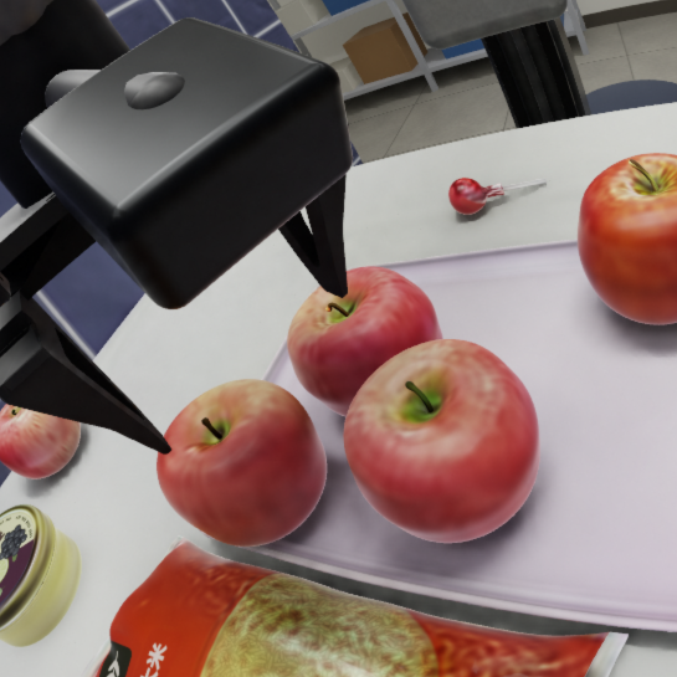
The distance of the red apple located at (465, 424) from the spot at (649, 331) is about 5 inches.
Measured point to point, the spot at (15, 348) and the spot at (184, 266) are 4 inches apart.
The spot at (209, 436) and the spot at (567, 470) sit about 6 inches from each other.
The picture puts the spot at (15, 348) at a depth of 5 inches.
Out of the spot at (567, 470) and the spot at (614, 611), closest to the camera is the spot at (614, 611).
